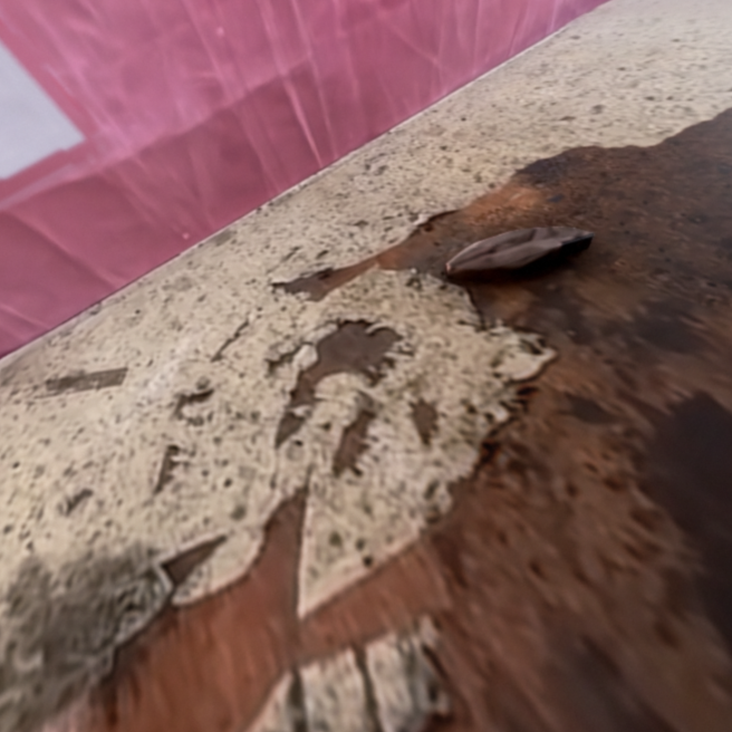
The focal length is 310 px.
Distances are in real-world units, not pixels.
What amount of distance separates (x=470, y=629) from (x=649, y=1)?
1.705ft

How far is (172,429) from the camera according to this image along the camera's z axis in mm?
147

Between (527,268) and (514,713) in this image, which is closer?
(514,713)

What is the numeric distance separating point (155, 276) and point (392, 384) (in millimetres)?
189

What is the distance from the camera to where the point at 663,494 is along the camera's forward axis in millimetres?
93

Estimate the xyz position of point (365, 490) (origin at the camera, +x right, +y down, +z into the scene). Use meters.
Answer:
(0.000, 0.043, 0.114)

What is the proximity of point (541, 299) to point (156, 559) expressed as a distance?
18.5 centimetres

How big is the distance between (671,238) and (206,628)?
0.240 m

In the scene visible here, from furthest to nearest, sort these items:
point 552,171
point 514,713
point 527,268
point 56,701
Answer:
point 552,171 → point 527,268 → point 56,701 → point 514,713

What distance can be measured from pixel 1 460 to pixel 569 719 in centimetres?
24.4

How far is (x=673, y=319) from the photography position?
0.119 m

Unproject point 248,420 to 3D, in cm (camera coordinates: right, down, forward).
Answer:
(-5.1, 2.3, 14.0)

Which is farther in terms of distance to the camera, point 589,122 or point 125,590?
point 589,122

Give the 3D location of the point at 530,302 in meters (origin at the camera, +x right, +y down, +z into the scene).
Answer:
(0.074, -0.029, 0.138)

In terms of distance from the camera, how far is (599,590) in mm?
86

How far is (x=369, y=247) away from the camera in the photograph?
0.599ft

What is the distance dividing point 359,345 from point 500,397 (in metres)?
0.065

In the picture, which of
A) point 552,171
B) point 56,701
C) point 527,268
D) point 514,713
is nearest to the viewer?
point 514,713

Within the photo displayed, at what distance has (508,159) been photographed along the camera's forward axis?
19.8 centimetres

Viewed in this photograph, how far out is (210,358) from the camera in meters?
0.164

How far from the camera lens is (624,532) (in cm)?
9.1

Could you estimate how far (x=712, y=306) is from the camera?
4.67 inches
